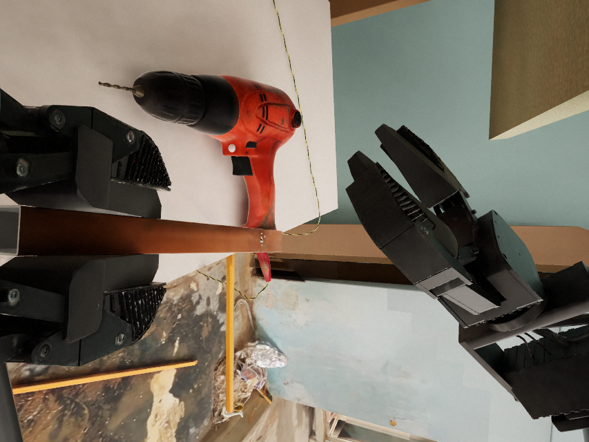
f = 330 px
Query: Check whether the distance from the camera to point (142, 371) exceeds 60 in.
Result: No.
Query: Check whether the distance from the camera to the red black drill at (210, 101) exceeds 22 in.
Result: No.
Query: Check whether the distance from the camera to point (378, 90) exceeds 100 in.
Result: No.
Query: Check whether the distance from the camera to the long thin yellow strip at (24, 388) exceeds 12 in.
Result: Yes.
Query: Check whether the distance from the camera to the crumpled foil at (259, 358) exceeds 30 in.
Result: Yes.
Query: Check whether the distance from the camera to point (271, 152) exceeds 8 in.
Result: Yes.
